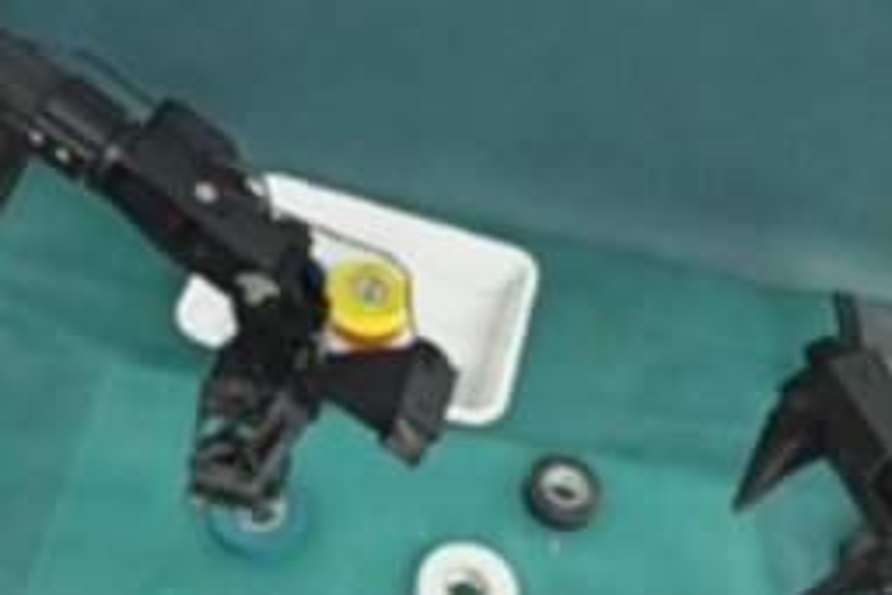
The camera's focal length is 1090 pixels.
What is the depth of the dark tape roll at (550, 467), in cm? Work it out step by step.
Real size: about 6.4 cm
Edges: (528, 475), (597, 509)
Apparent size = sqrt((597 - 528)^2 + (509 - 475)^2) = 77 px
Depth = focal length * real size / apparent size = 1090 * 6.4 / 77 = 90.6 cm
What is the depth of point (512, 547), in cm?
88.6
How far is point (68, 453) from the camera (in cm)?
85.1
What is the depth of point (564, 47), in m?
1.020
